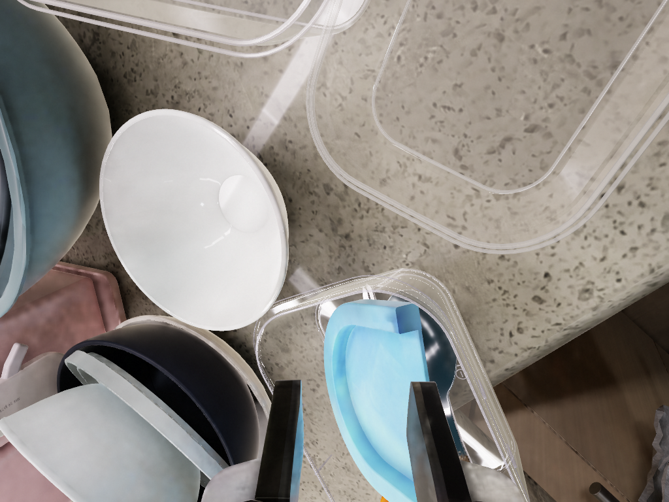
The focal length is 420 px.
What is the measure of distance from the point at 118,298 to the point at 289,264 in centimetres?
18.4

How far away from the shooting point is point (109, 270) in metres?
0.38

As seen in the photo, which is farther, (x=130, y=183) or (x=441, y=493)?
(x=130, y=183)

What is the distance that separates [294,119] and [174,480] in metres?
0.24

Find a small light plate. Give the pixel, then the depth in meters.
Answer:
(123,385), 0.252 meters

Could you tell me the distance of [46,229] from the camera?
0.768 feet

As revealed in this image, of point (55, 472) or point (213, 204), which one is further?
point (213, 204)

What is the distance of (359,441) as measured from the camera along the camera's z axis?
270mm

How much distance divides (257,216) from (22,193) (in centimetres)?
12.7

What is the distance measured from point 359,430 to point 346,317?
0.270 ft

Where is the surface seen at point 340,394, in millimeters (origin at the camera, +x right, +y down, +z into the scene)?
(4, 97, 284)

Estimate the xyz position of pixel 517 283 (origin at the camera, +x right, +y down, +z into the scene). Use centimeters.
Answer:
(10.2, 1.8, 23.6)

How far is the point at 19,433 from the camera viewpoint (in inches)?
9.55

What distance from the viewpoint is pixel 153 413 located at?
247 millimetres

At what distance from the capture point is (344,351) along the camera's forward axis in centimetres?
28.2

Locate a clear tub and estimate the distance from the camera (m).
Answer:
(468, 138), 0.217 m

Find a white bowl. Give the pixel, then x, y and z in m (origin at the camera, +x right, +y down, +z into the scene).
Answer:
[185,202], at (-0.101, -0.033, 0.285)

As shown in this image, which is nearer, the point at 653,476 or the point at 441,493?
the point at 441,493

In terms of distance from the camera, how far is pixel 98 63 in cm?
29.7

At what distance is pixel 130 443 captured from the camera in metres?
0.25
